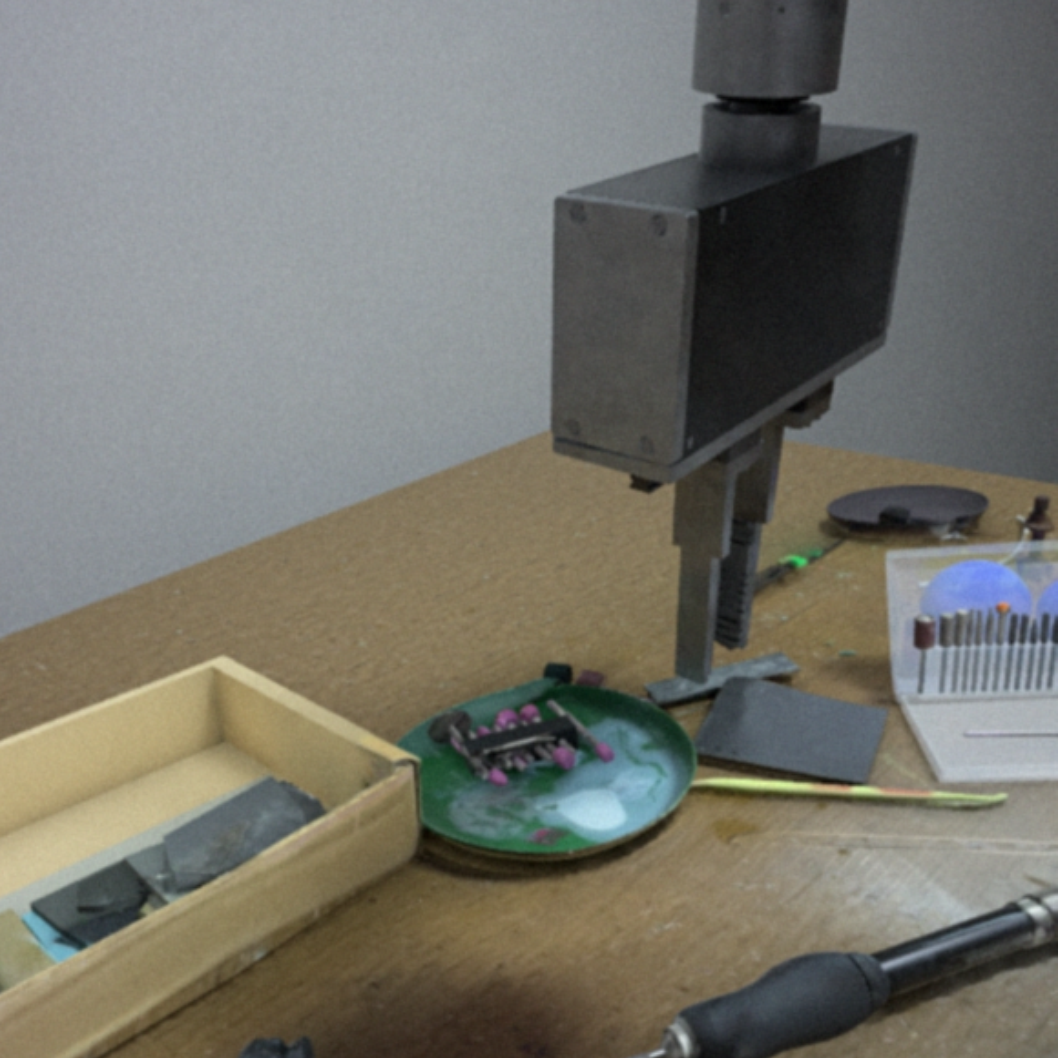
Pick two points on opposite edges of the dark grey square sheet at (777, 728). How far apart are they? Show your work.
Real size ~ 7.0 cm
Endpoints: (707, 712), (875, 752)
Apparent size = sqrt((875 - 707)**2 + (752 - 712)**2) = 173 px
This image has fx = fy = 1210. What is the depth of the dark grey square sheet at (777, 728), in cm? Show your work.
Depth = focal length * real size / apparent size = 1210 * 7.0 / 173 = 49.0 cm
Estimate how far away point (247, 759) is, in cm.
52.9
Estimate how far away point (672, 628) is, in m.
0.625
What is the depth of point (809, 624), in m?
0.617
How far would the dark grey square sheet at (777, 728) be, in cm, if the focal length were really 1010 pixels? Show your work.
Depth = focal length * real size / apparent size = 1010 * 7.0 / 173 = 40.9 cm
